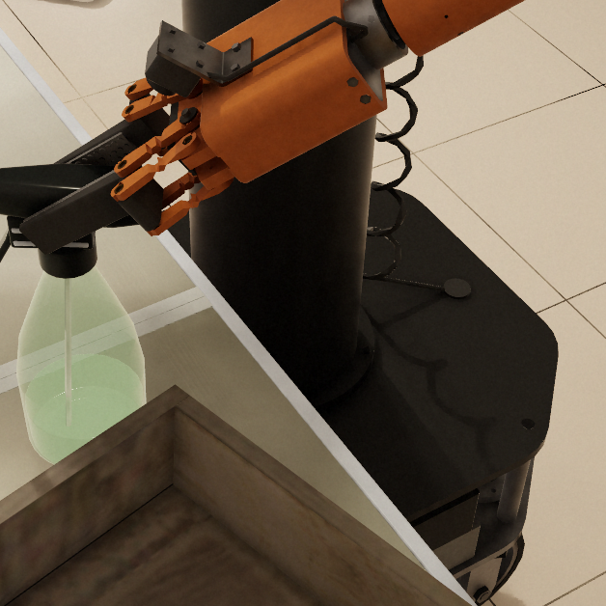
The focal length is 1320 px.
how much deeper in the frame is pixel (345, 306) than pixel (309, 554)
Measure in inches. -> 18.0
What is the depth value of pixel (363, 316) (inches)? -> 51.1
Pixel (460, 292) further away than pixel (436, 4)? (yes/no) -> Yes
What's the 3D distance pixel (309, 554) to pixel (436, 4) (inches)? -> 11.9
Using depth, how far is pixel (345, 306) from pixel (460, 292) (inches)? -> 8.0
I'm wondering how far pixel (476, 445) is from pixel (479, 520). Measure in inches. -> 5.6
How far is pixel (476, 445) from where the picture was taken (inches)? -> 47.2
